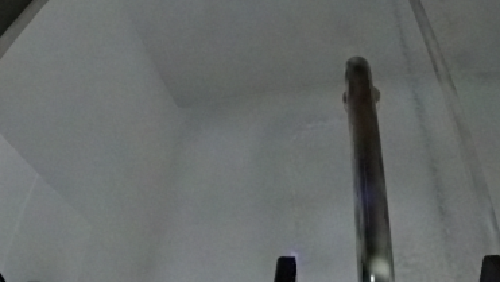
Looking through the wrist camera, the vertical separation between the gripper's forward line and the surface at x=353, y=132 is 41 mm up.
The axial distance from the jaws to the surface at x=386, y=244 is 58 mm.
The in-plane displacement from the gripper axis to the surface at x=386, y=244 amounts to 10 mm right and 14 mm down.
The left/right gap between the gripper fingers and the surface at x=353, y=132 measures 4 mm left.
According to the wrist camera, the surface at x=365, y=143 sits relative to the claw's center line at 36 mm up.
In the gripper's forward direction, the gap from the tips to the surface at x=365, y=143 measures 106 mm.
